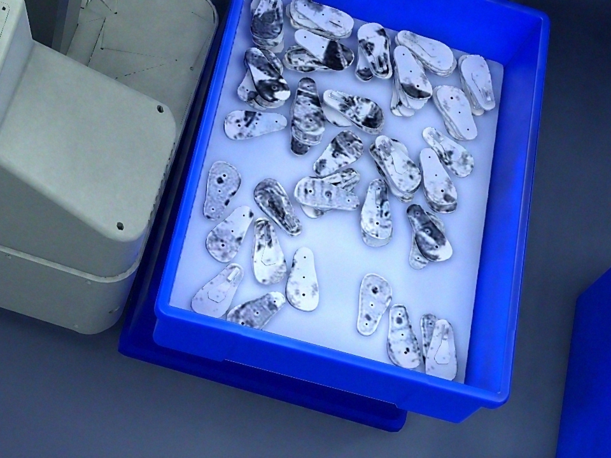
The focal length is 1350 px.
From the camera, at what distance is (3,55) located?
4.684 ft

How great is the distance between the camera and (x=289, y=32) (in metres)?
2.079

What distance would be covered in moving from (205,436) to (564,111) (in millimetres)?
905

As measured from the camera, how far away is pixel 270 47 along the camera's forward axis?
6.670 feet

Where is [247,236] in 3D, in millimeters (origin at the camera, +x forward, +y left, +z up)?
(1908, 81, -10)

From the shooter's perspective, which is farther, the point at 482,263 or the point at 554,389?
the point at 554,389

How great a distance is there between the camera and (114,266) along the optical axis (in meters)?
1.743

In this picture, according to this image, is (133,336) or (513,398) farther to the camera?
(513,398)

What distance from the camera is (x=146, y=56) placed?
1.933m

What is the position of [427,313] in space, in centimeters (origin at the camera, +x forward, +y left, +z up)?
(192.0, -17.4, -12.1)

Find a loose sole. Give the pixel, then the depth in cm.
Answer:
(301, 284), 189.0 cm

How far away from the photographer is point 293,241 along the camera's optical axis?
6.310ft

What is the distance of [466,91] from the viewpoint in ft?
6.915

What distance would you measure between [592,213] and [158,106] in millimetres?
899

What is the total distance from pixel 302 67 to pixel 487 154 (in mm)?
316

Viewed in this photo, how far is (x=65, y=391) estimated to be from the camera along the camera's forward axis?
1.957 metres

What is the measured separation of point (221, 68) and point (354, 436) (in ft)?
1.951

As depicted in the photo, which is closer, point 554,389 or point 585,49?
point 554,389
